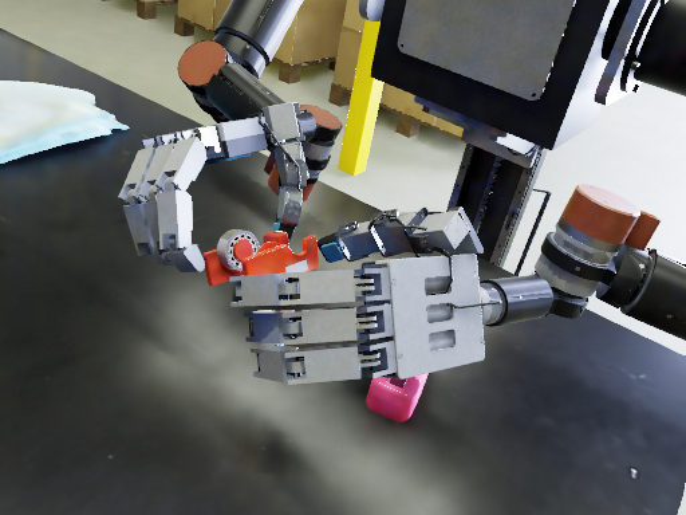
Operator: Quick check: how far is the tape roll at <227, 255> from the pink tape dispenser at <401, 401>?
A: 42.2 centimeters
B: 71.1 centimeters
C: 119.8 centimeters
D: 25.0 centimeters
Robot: D
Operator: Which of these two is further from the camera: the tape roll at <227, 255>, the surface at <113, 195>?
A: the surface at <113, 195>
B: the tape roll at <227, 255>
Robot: A
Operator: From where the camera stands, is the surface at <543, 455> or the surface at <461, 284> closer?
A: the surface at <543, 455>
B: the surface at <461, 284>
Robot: B
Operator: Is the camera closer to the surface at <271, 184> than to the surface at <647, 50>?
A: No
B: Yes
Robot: A
